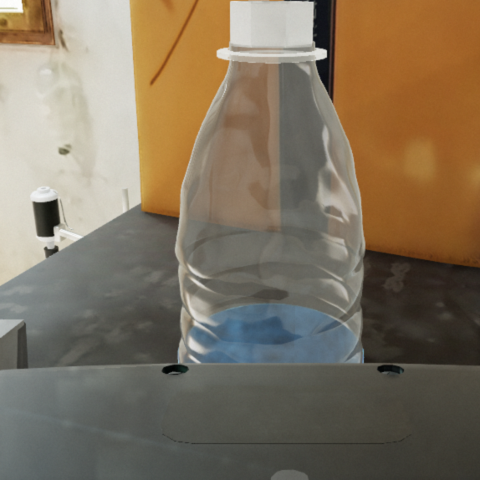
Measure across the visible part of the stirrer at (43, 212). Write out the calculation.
Physical size ~ 11.5 cm
Opposite edges: (32, 192), (61, 241)
Size in the image = sqrt((61 - 32)**2 + (241 - 192)**2) = 57 px
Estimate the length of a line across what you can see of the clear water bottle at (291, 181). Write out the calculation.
Physical size ~ 5.2 cm
Opposite edges: (183, 181), (357, 181)
Size in the image = 357 - 183 = 174 px
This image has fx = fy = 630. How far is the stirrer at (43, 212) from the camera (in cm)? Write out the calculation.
Distance = focal length * physical size / size in the image = 630 * 11.5 / 57 = 127.1 cm
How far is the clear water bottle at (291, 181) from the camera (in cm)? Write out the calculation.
Distance = focal length * physical size / size in the image = 630 * 5.2 / 174 = 18.8 cm
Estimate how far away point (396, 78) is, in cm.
50.0
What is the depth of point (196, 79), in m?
0.579
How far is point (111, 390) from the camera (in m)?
0.065
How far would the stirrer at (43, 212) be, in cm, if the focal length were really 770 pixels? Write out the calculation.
Distance = focal length * physical size / size in the image = 770 * 11.5 / 57 = 155.4 cm
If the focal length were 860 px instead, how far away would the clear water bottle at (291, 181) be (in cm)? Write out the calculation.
Distance = focal length * physical size / size in the image = 860 * 5.2 / 174 = 25.7 cm
